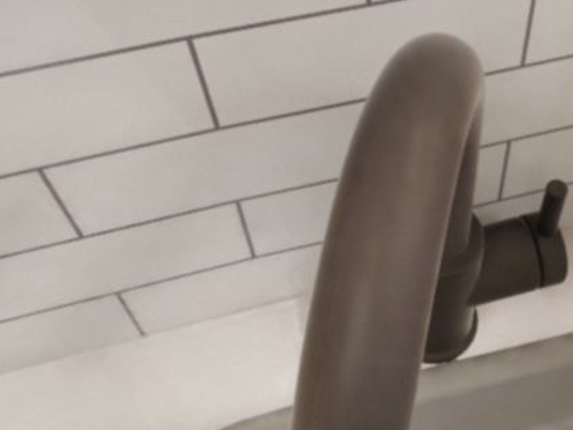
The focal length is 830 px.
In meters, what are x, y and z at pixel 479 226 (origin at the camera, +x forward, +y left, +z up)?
(0.278, -0.066, -0.004)

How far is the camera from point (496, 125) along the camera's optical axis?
0.915ft

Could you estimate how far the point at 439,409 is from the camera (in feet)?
1.05

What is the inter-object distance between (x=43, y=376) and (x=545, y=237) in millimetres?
200

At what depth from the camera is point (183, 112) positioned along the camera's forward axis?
24.6 centimetres

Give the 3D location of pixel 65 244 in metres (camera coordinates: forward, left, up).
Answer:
(0.285, 0.070, -0.010)

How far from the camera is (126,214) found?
10.97 inches

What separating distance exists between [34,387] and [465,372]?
0.17 m

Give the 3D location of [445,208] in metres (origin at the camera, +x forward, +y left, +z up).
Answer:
(0.142, -0.028, 0.001)

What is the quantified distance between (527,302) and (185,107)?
0.551ft

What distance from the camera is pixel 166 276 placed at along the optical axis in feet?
1.03

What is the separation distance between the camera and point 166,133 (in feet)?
0.83

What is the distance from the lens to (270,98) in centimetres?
24.8

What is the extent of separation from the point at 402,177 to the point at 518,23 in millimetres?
125

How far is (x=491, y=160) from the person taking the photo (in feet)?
0.97

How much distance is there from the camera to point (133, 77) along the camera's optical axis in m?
0.23
